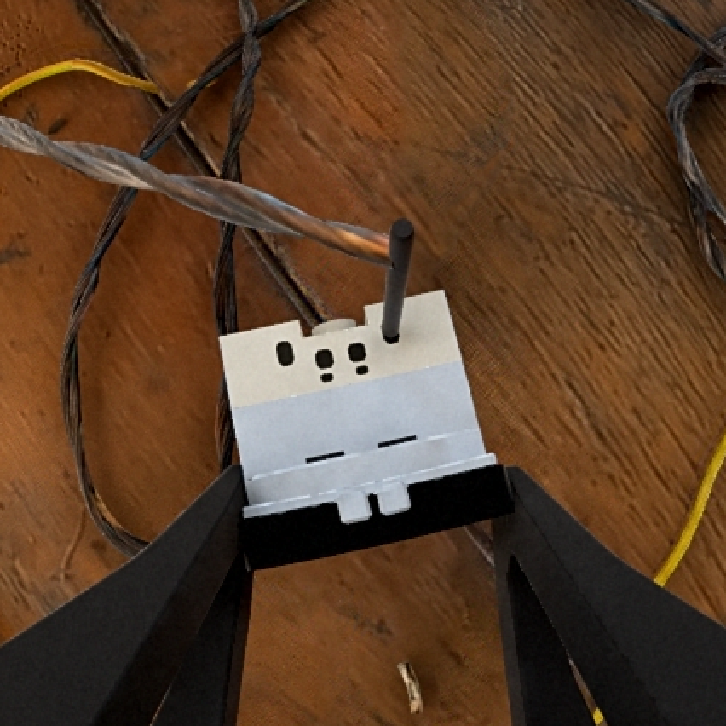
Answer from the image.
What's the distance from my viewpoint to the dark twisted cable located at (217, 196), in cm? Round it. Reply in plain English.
Approximately 8 cm.
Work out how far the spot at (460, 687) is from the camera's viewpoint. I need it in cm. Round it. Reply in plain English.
16 cm.
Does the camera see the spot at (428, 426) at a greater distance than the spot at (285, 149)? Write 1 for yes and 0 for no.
0
